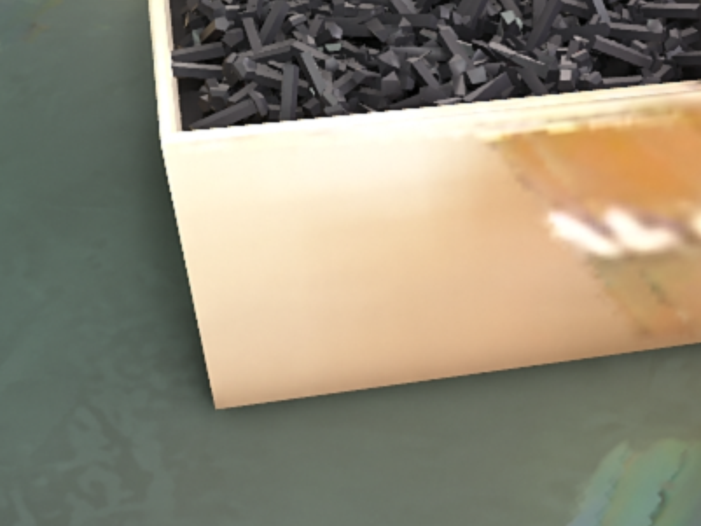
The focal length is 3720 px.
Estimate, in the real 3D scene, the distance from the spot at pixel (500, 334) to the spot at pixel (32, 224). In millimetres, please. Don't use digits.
one hundred sixty-two millimetres
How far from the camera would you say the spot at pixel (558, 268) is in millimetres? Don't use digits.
one thousand twenty-five millimetres
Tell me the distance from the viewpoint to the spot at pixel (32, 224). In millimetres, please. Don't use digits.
one thousand one hundred sixteen millimetres
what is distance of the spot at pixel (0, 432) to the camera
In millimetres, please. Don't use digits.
one thousand forty-three millimetres
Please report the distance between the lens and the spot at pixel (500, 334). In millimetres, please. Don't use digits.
one thousand thirty-six millimetres
